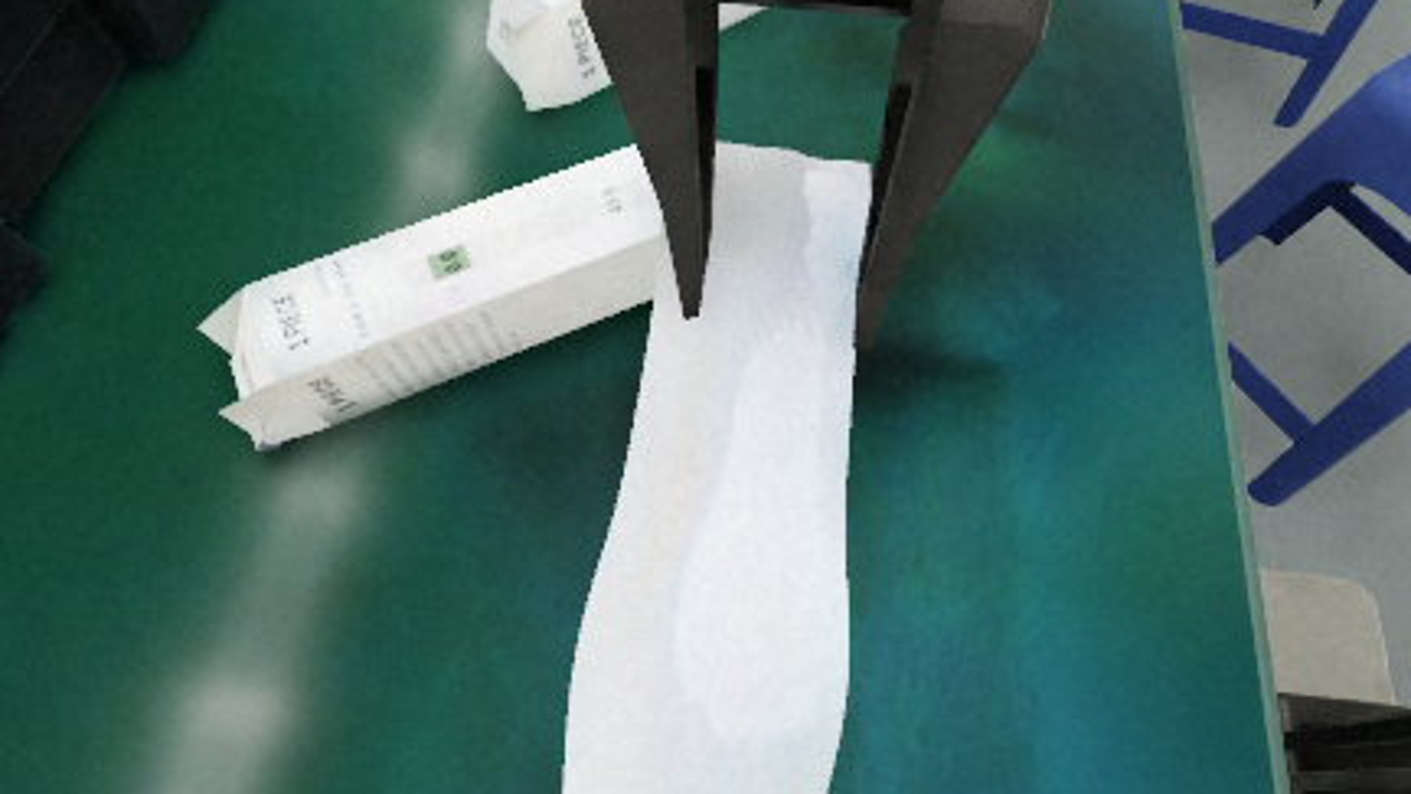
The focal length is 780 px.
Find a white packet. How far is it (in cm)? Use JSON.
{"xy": [729, 704], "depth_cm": 15.0}
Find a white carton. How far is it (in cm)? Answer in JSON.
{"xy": [530, 269], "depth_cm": 27.0}
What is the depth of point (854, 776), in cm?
25.1
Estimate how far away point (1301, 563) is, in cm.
105.2
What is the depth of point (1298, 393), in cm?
114.4
